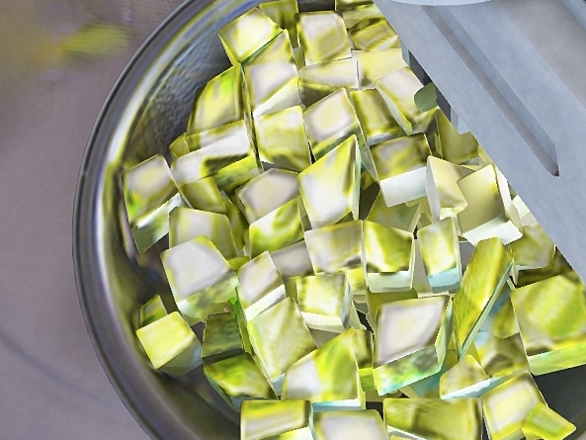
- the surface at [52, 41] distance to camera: 46.1 centimetres
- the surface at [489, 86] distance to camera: 21.7 centimetres
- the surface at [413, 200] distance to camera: 34.2 centimetres
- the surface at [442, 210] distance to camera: 30.3 centimetres
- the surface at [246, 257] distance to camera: 33.3 centimetres
